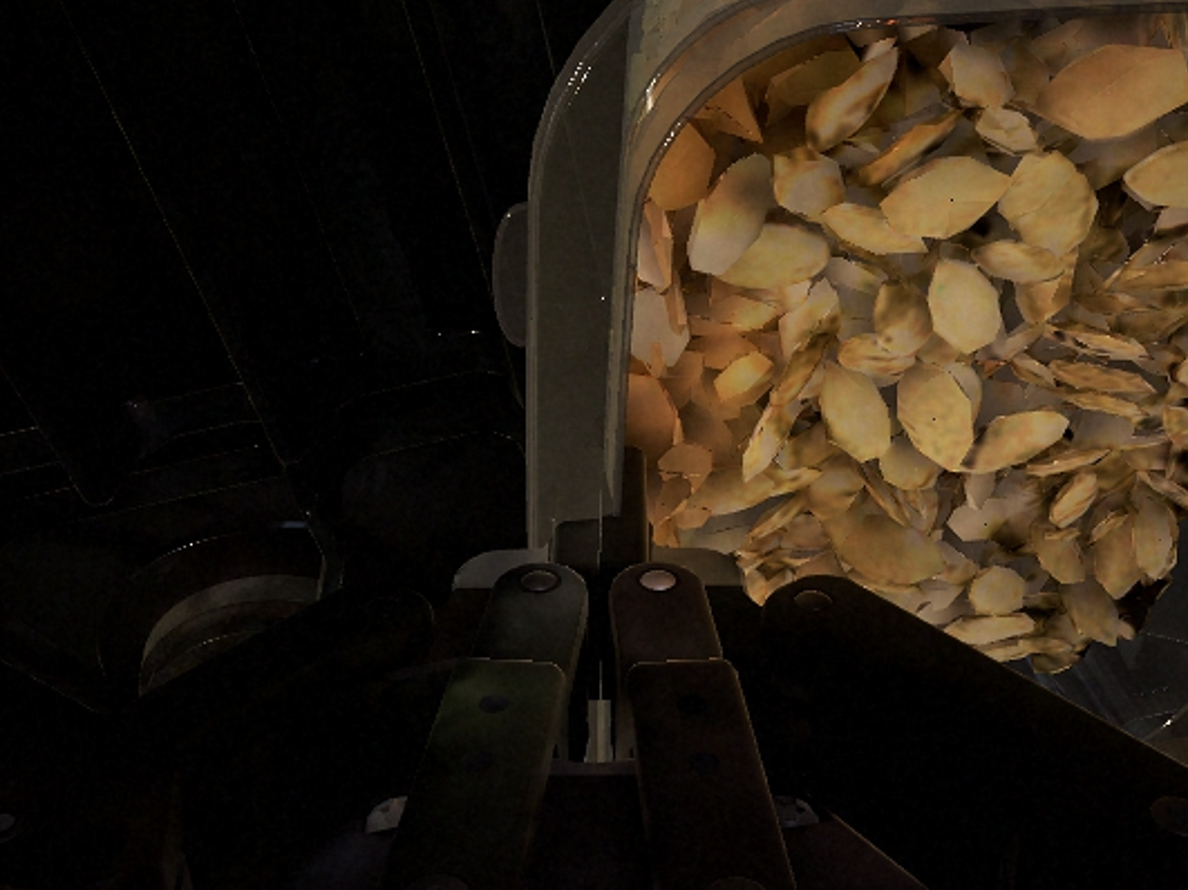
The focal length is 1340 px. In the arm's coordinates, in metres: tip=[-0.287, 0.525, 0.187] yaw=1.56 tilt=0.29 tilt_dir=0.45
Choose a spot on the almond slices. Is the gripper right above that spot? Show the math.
Almond slices: pixel (884, 421)
Where the gripper would land: (522, 50)
Error right in the picture ≈ 0.047 m
Error up in the picture ≈ 0.005 m (as if seen from straight overhead; perspective puts the point's pixel below the landing spot)
Picture right, in the arm's axes = (cos(yaw), sin(yaw)) = (cos(1.56), sin(1.56)) = (0.011, 1.000)
Picture up, in the arm's axes = (-sin(yaw), cos(yaw)) = (-1.000, 0.011)
Move = error right * picture right + error up * picture up = 0.047 * (0.011, 1.000) + 0.005 * (-1.000, 0.011) = (-0.004, 0.047) m
Goal = tip + move = (-0.287, 0.525) + (-0.004, 0.047) = (-0.291, 0.572) m
Distance to move = sqrt((-0.004)^2 + 0.047^2) = 0.047 m
Lined up (within 0.02 m)? 0.047 >= 0.02, so no
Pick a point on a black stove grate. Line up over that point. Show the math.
Black stove grate: pixel (104, 459)
Where the gripper would land: (522, 50)
Error right in the picture ≈ -0.116 m
Error up in the picture ≈ -0.083 m
Picture right, in the arm's axes = (cos(yaw), sin(yaw)) = (cos(1.56), sin(1.56)) = (0.011, 1.000)
Picture up, in the arm's axes = (-sin(yaw), cos(yaw)) = (-1.000, 0.011)
Move = error right * picture right + error up * picture up = -0.116 * (0.011, 1.000) + (-0.083) * (-1.000, 0.011) = (0.082, -0.117) m
Goal = tip + move = (-0.287, 0.525) + (0.082, -0.117) = (-0.205, 0.408) m
Distance to move = sqrt(0.082^2 + (-0.117)^2) = 0.143 m
Lined up before moving (within 0.02 m)? 0.143 >= 0.02, so no
